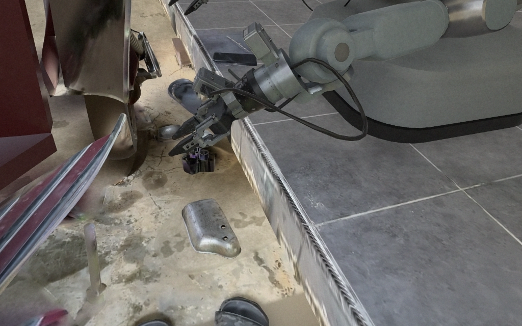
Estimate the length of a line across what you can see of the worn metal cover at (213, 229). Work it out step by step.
Physical span: about 10.6 cm
Edges: (190, 241), (228, 222)
Apparent span = sqrt((228 - 190)^2 + (241 - 222)^2) = 42 px
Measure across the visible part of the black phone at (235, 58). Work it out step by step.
Physical span: about 16.5 cm
Edges: (212, 57), (256, 60)
Apparent span = sqrt((256 - 212)^2 + (60 - 57)^2) = 44 px
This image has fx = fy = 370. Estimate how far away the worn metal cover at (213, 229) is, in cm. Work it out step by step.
Depth = focal length * physical span / apparent span = 370 * 10.6 / 42 = 93.4 cm
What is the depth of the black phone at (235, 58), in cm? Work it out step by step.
Depth = focal length * physical span / apparent span = 370 * 16.5 / 44 = 138.8 cm
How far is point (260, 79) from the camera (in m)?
0.567
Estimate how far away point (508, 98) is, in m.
0.967
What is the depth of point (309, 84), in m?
0.602
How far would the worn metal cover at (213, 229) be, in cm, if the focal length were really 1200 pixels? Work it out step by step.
Depth = focal length * physical span / apparent span = 1200 * 10.6 / 42 = 302.9 cm
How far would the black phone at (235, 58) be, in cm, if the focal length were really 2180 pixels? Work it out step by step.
Depth = focal length * physical span / apparent span = 2180 * 16.5 / 44 = 817.5 cm
